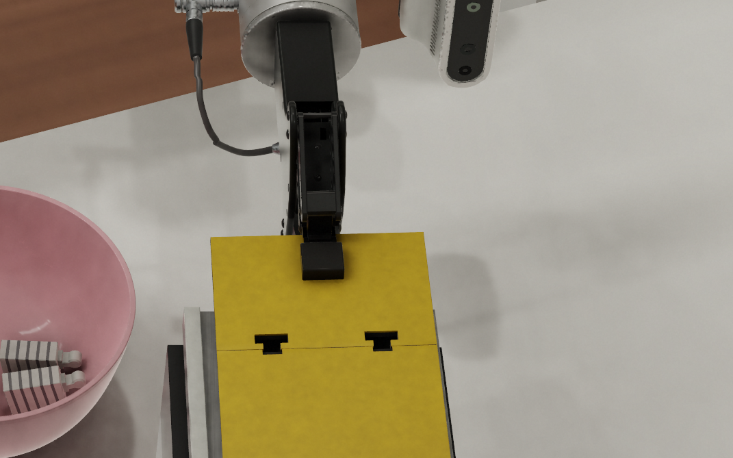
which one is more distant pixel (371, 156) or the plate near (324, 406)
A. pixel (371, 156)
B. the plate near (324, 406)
A

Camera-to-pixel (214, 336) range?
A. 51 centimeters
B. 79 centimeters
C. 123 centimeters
C

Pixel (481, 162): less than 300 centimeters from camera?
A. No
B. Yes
B

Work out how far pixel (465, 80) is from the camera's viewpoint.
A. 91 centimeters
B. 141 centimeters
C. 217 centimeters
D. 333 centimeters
B

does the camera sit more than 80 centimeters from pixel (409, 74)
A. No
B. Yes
B

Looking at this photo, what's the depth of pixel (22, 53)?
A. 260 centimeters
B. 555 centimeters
A

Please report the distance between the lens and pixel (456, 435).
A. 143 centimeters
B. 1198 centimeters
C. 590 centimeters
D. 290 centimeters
A

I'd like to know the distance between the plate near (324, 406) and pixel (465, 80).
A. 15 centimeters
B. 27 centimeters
B

